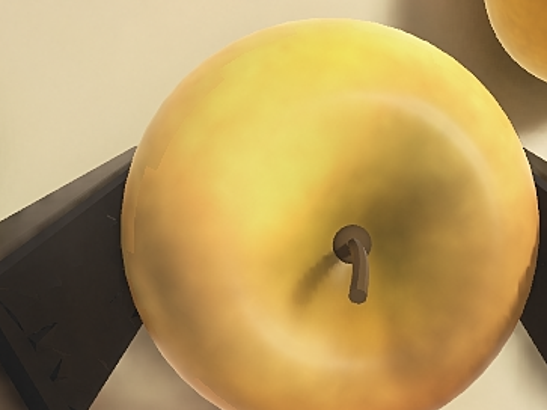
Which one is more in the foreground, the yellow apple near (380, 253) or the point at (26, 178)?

the yellow apple near (380, 253)

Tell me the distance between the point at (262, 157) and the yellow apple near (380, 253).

22 mm

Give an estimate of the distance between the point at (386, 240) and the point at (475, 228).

13 mm

